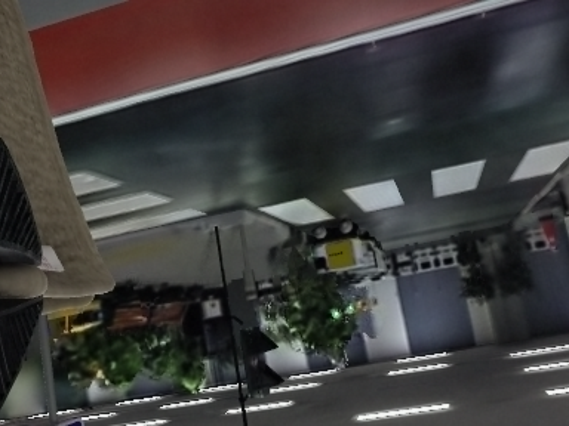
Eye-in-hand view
Question: Report the depth value at the point at (9, 274). I need it in mm. Answer in JSON.
Answer: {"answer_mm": 172}

Question: As seen in the photo, which lies farther from the camera: the point at (9, 164) or the point at (36, 138)? Answer in JSON.
Answer: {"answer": "point at (36, 138)"}

Question: How far is the point at (12, 292) from me, looking through this camera in mm? Answer in JSON.
Answer: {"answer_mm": 173}

Question: Is the point at (52, 197) less than 100 mm away from where the picture was taken? Answer in JSON.
Answer: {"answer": false}

Question: How far is the point at (3, 111) from me, looking through this camera in mm? Answer in JSON.
Answer: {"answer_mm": 267}

